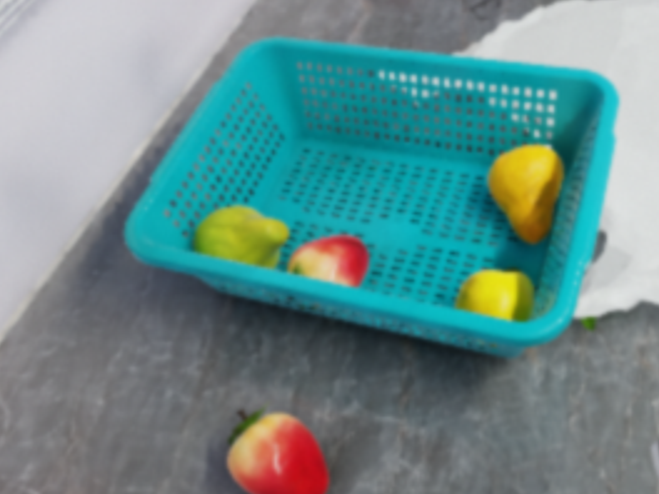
**Question:** Guess how far the point at (66, 358) is from the lens. Give it in inches.
**Answer:** 25.4

**Question:** Which one's further back, the point at (520, 3) or the yellow-orange fruit seen at (532, 183)?
**Answer:** point at (520, 3)

**Question:** depth of the teal plastic basket seen at (270, 83)
Give it in inches.
**Answer:** 27.5

**Question:** What's the as-the-crow-flies distance from the yellow-orange fruit seen at (532, 183) to the point at (520, 3) in inches?
**Answer:** 13.0

**Question:** Report the depth value at the point at (253, 437). Give it in inches.
**Answer:** 19.5

